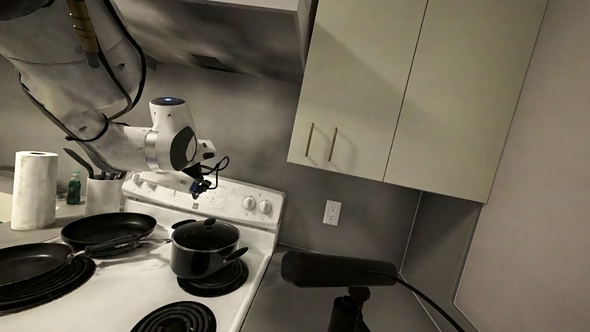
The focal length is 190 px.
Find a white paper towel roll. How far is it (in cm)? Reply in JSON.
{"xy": [30, 181], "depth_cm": 70.3}
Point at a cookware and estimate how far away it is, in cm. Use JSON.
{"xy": [224, 237], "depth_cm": 67.9}
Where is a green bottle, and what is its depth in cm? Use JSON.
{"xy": [73, 199], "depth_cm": 95.7}
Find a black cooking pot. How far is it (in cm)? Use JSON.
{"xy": [191, 263], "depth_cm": 60.0}
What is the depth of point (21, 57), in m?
0.17
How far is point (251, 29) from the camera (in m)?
0.53
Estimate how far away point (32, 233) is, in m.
0.71
